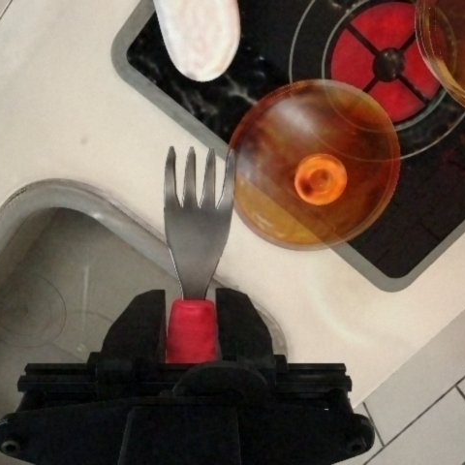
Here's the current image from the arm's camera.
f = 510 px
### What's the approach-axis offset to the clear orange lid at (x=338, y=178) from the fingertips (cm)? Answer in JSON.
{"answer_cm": 4.9}

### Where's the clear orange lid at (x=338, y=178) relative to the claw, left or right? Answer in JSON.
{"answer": "right"}

